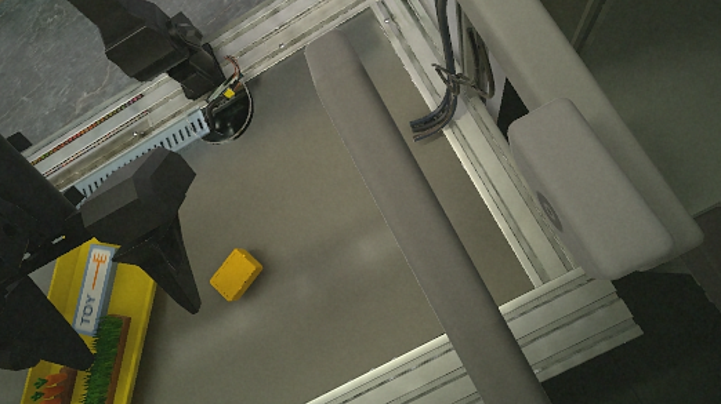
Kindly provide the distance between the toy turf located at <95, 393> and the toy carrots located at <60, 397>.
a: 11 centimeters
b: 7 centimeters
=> b
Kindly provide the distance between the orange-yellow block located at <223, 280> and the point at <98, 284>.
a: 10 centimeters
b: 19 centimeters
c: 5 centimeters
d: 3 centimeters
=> b
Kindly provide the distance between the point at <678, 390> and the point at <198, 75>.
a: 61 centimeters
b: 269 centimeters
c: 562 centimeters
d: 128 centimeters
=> d
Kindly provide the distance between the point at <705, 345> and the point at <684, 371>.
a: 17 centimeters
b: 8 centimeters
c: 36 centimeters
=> b
